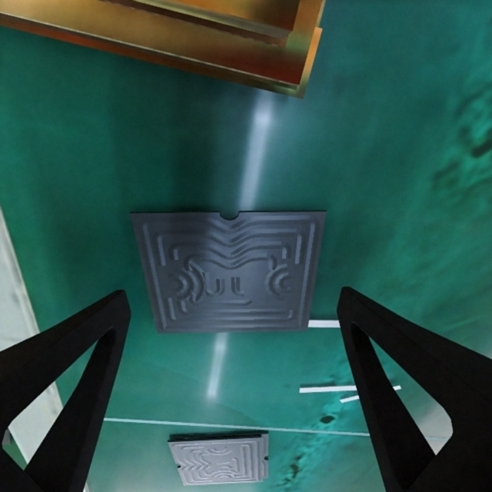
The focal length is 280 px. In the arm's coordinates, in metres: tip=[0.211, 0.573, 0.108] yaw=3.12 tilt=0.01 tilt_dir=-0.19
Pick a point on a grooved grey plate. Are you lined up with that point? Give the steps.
Grooved grey plate: pixel (274, 260)
Spot straight below the gripper: (235, 276)
Error right in the image ≈ 0.018 m
Error up in the image ≈ 0.008 m
Image right, in the arm's axes = (cos(yaw), sin(yaw)) = (cos(3.12), sin(3.12)) = (-1.000, 0.022)
Image up, in the arm's axes = (-sin(yaw), cos(yaw)) = (-0.022, -1.000)
Move = error right * image right + error up * image up = 0.018 * (-1.000, 0.022) + 0.008 * (-0.022, -1.000) = (-0.018, -0.008) m
New position = tip + move = (0.211, 0.573) + (-0.018, -0.008) = (0.193, 0.565) m
Length of the move = sqrt((-0.018)^2 + (-0.008)^2) = 0.01970 m
Lined up (within 0.02 m)? 0.01970 < 0.02, so yes
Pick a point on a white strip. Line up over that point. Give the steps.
White strip: pixel (353, 387)
Spot straight below the gripper: (235, 276)
Error right in the image ≈ 0.075 m
Error up in the image ≈ -0.090 m
Image right, in the arm's axes = (cos(yaw), sin(yaw)) = (cos(3.12), sin(3.12)) = (-1.000, 0.022)
Image up, in the arm's axes = (-sin(yaw), cos(yaw)) = (-0.022, -1.000)
Move = error right * image right + error up * image up = 0.075 * (-1.000, 0.022) + (-0.090) * (-0.022, -1.000) = (-0.073, 0.092) m
New position = tip + move = (0.211, 0.573) + (-0.073, 0.092) = (0.138, 0.665) m
Length of the move = sqrt((-0.073)^2 + 0.092^2) = 0.117 m
Lined up before moving (within 0.02 m)? 0.117 >= 0.02, so no
